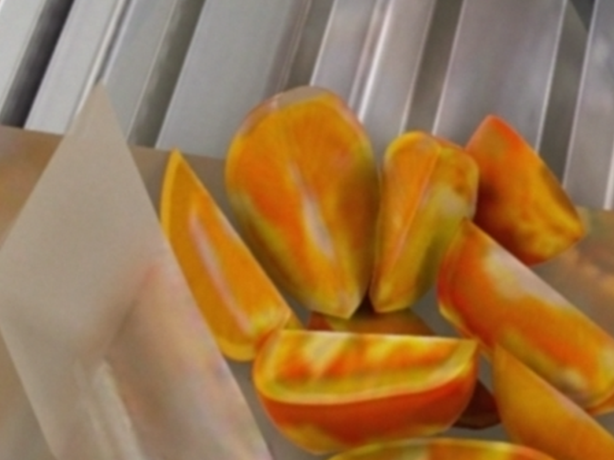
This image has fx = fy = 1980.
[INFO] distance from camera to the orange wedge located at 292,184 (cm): 54
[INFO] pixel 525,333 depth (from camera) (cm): 52
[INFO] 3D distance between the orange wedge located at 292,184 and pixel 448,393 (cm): 8
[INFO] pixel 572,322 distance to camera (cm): 51
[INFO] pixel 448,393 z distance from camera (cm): 50
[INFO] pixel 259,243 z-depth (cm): 55
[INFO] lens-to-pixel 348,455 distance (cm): 49
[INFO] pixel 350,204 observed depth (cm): 55
